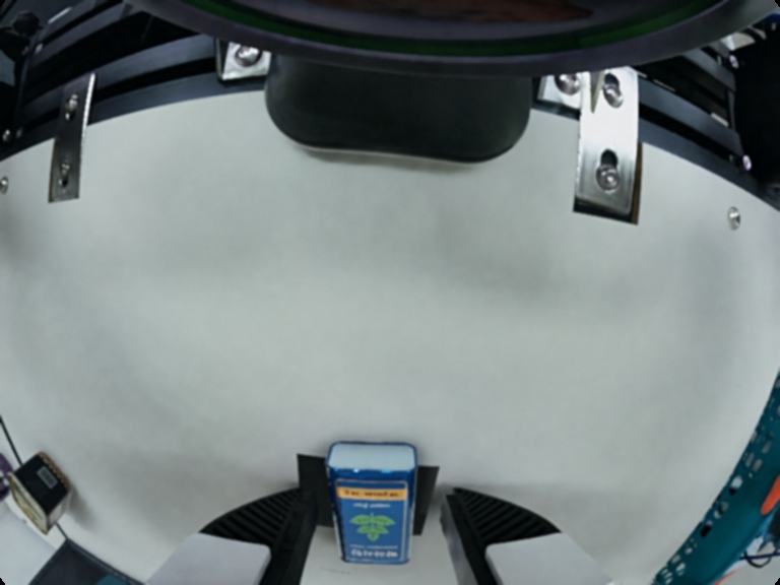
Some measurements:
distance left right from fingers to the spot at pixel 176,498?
left: 138 millimetres
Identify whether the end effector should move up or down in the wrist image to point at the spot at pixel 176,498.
down
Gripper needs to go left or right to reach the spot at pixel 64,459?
left
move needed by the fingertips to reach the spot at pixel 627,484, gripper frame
right: 162 millimetres / down: 19 millimetres / forward: 15 millimetres
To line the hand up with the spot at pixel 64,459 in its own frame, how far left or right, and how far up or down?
left: 282 millimetres / down: 39 millimetres
